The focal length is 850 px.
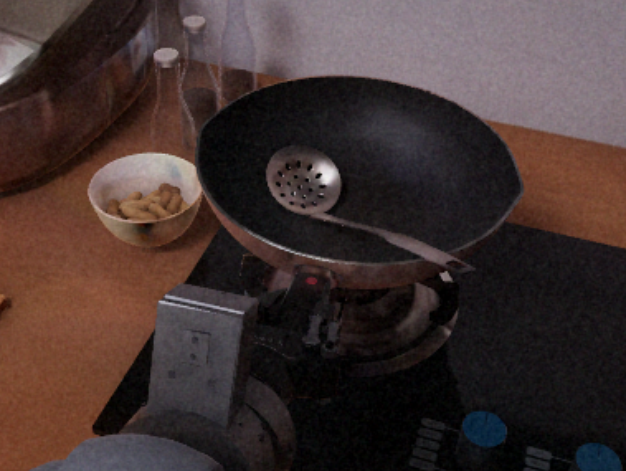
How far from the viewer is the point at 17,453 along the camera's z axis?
0.717 metres

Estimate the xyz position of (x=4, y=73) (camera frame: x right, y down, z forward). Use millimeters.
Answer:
(-310, -163, 865)

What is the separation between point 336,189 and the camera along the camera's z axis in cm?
82.7

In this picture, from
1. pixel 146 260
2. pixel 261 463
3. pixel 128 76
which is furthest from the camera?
pixel 128 76

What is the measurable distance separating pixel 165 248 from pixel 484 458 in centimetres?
40.9

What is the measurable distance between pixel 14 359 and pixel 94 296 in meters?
0.102

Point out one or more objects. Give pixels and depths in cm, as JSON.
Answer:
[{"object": "steel slotted spoon", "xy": [317, 164], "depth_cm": 83.6}, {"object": "pan support", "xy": [438, 316], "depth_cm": 82.1}, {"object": "white bowl", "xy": [152, 166], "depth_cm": 94.0}, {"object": "glass bottle", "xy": [238, 38], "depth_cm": 107.1}]

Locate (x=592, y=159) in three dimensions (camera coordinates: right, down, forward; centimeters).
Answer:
(35.3, -9.6, 107.2)

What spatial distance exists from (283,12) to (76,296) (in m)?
0.490

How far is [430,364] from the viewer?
2.611 feet

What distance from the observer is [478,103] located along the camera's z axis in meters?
1.122

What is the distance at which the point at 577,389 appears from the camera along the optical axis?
77.9 centimetres

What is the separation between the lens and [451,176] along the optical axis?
32.47 inches

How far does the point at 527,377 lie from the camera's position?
0.787 metres

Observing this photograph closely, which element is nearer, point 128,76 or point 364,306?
point 364,306

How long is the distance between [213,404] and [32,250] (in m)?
0.592

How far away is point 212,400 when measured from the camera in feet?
1.234

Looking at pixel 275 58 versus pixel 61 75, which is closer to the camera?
pixel 61 75
